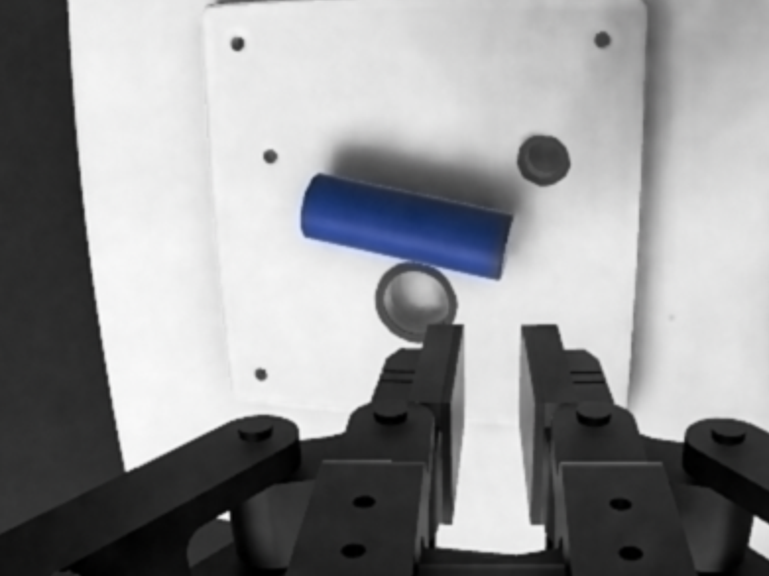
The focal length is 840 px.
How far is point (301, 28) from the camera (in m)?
0.197
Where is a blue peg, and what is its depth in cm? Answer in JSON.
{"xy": [378, 213], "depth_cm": 19.2}
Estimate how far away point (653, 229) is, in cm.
20.5
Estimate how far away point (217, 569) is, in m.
0.113
